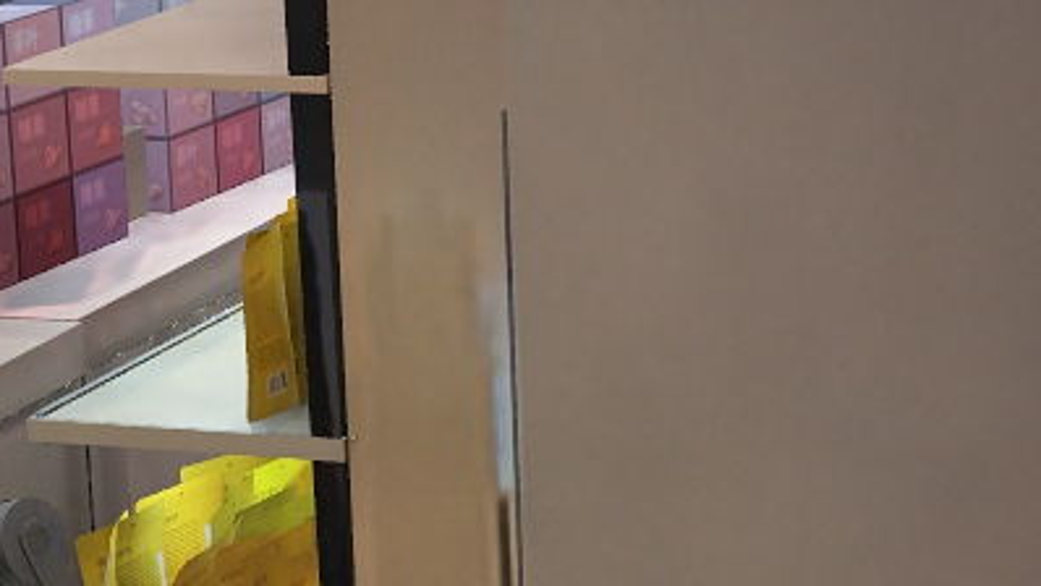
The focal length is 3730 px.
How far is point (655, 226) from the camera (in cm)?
360.7
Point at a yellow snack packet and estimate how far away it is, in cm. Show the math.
Position in the image: (273, 328)
Edge pixels: (266, 235), (272, 415)
Size in pixels = sqrt((272 - 266)**2 + (415 - 235)**2) = 180 px
Actual size ~ 18.6 cm
Distance = focal length * actual size / size in pixels = 3730 * 18.6 / 180 = 385.4 cm
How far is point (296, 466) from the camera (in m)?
4.323
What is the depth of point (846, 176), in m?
3.519
